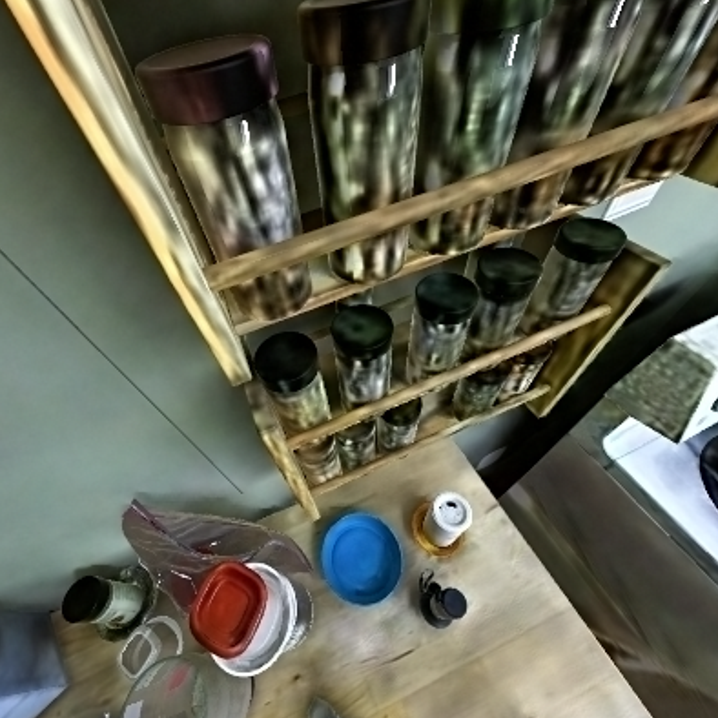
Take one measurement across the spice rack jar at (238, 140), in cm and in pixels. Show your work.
Real size ~ 3.9 cm
Edges: (175, 162), (284, 125)
Size in the image = sqrt((284 - 175)**2 + (162 - 125)**2) = 115 px
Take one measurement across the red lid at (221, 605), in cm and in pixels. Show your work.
Real size ~ 6.9 cm
Edges: (196, 593), (259, 624)
Size in the image = sqrt((259 - 196)**2 + (624 - 593)**2) = 70 px
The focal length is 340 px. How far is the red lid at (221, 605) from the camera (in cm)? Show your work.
Distance = focal length * real size / size in the image = 340 * 6.9 / 70 = 33.5 cm
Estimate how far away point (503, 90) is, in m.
0.124
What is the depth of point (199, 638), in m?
0.311
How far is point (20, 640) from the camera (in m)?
0.453
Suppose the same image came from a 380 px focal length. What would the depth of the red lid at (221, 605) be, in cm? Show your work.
Distance = focal length * real size / size in the image = 380 * 6.9 / 70 = 37.5 cm
